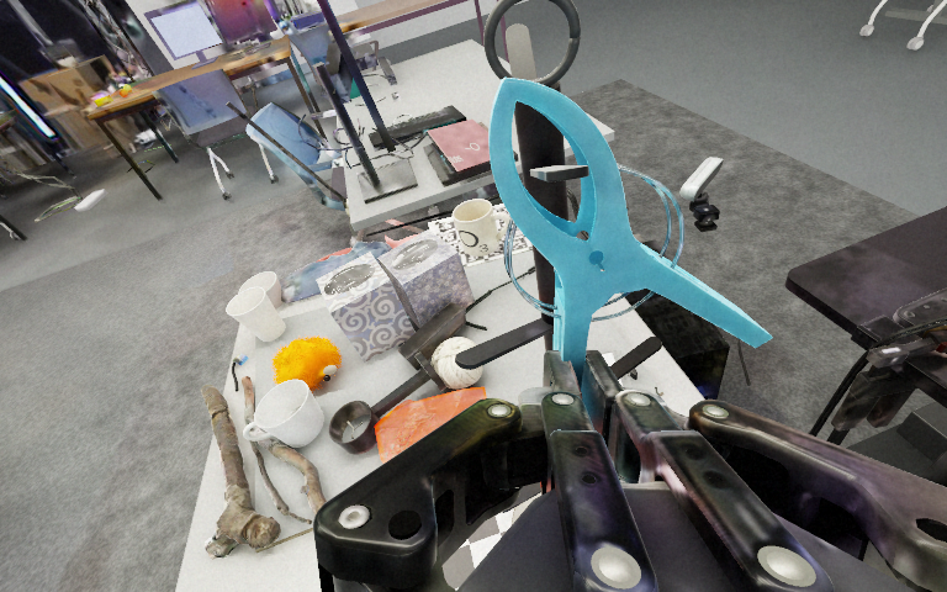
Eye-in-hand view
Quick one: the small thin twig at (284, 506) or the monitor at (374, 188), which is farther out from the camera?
the monitor
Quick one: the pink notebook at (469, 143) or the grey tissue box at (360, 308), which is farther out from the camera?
the pink notebook
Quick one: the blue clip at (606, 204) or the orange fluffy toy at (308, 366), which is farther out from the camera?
the orange fluffy toy
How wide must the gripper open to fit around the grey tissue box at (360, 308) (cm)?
11.1 cm
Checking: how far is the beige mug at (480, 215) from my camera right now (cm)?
97.6 cm
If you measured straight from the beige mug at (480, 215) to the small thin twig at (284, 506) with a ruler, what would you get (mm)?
656 mm
